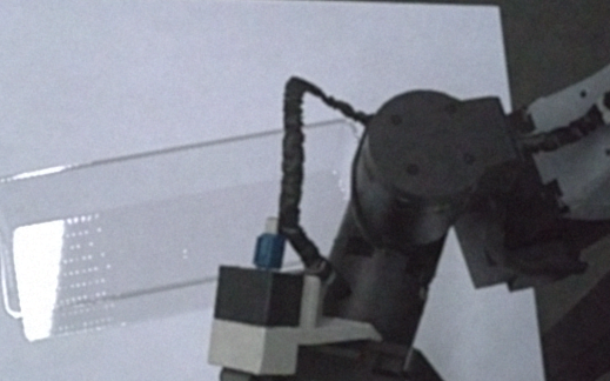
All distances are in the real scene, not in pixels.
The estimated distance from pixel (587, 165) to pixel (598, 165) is 0.6 centimetres.
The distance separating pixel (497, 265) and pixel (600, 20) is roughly 128.0 centimetres.
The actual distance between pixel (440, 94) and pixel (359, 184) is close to 5.9 centimetres.
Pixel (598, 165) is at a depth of 52.2 centimetres.
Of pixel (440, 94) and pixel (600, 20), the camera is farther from pixel (600, 20).
